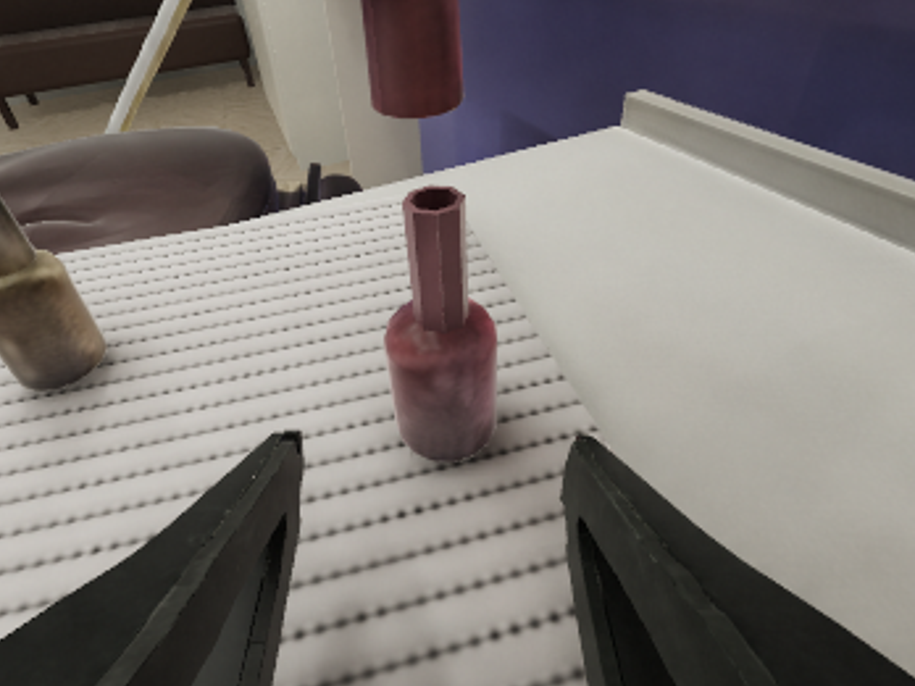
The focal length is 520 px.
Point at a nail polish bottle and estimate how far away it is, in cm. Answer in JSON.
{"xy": [11, 321], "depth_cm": 14.6}
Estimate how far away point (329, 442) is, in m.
0.139
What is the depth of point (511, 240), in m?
0.221
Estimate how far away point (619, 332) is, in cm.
17.0
